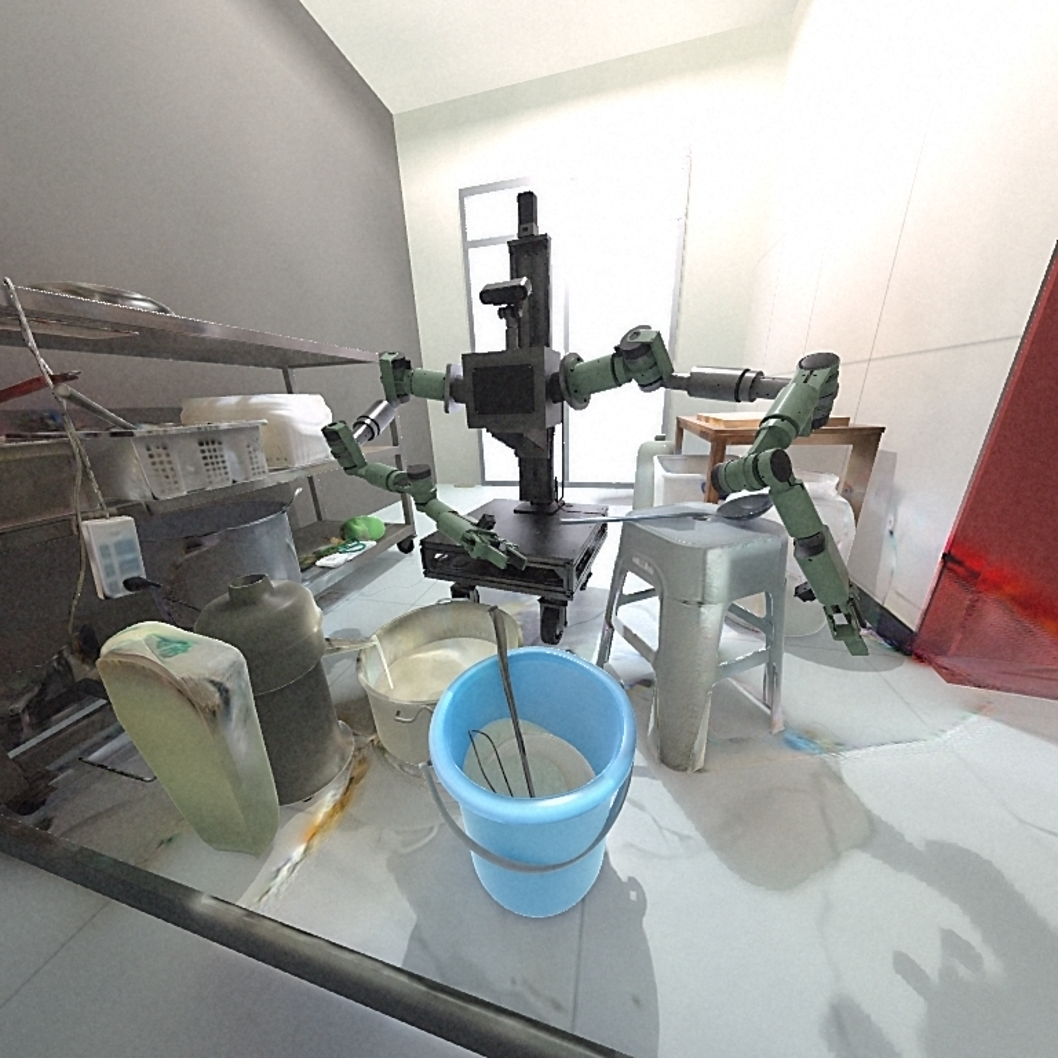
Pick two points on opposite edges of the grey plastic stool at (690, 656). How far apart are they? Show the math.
Physical size ≈ 57.2 cm
Edge pixels: (688, 772), (693, 516)
Size in pixels = √((693 - 688)² + (772 - 516)²) = 256 px
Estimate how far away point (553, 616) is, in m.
1.17
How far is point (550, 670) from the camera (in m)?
0.75
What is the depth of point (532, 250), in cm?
121.5
